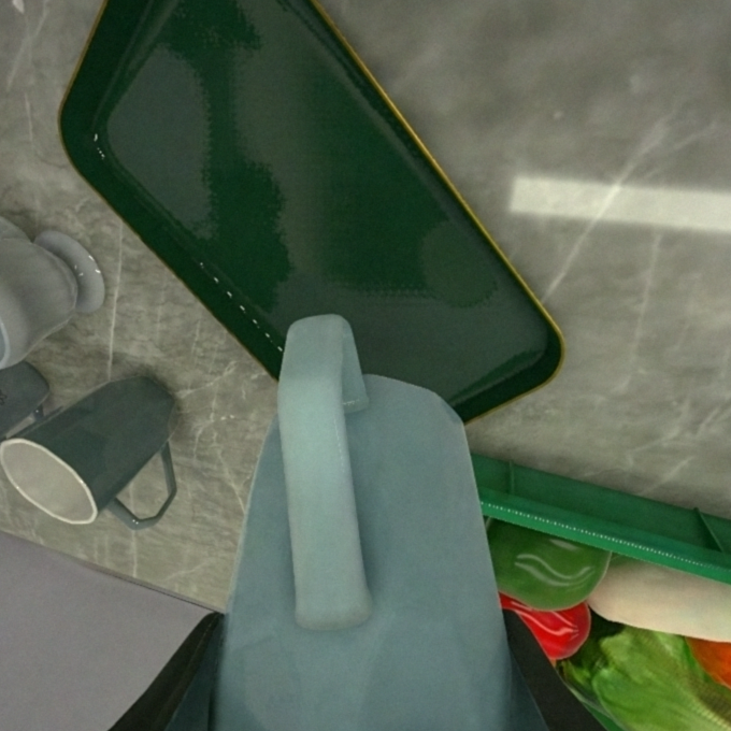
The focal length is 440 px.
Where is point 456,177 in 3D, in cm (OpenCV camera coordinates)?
(5.1, -10.5, 25.0)

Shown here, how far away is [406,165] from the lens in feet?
0.82

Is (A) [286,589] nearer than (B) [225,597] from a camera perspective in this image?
Yes

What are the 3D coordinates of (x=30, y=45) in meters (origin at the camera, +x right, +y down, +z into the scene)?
(-0.213, -0.203, 0.290)

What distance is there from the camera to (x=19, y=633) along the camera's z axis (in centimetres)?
56.8

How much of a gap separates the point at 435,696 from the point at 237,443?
35.8 cm

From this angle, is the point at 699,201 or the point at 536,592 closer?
the point at 699,201

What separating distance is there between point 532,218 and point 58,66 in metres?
0.31

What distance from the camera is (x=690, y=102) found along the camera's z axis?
204 mm

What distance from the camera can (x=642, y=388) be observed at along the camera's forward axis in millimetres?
274

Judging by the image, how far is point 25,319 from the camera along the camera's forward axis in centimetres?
30.1

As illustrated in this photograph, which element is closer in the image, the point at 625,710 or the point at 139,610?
the point at 625,710

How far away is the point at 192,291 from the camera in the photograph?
1.030 ft

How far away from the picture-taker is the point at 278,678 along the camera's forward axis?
0.09m

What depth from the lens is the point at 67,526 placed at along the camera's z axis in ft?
2.00

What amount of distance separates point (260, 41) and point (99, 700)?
2.188ft

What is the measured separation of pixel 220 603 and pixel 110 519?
0.589 ft
